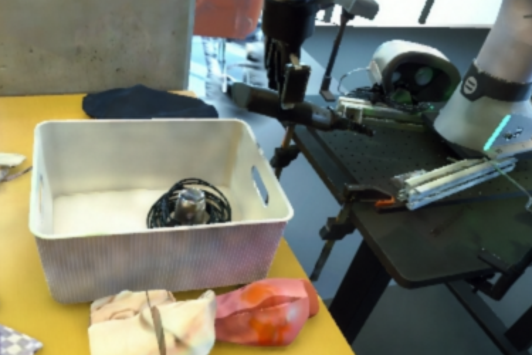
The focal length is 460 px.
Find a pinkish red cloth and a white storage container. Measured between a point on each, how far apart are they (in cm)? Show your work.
Pinkish red cloth: pixel (287, 301), depth ≈ 70.2 cm
White storage container: pixel (84, 263), depth ≈ 65.8 cm
Gap in the image plane ≈ 30.3 cm
Depth gap = 70.2 - 65.8 = 4.4 cm
Distance = √(gap in the image plane² + depth gap²) = √(30.3² + 4.4²) = 30.6 cm
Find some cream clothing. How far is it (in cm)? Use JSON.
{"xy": [146, 344], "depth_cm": 57.7}
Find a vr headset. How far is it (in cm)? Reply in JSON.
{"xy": [396, 73], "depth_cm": 105.3}
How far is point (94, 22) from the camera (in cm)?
109.0
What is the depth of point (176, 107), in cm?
119.5
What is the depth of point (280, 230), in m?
0.711
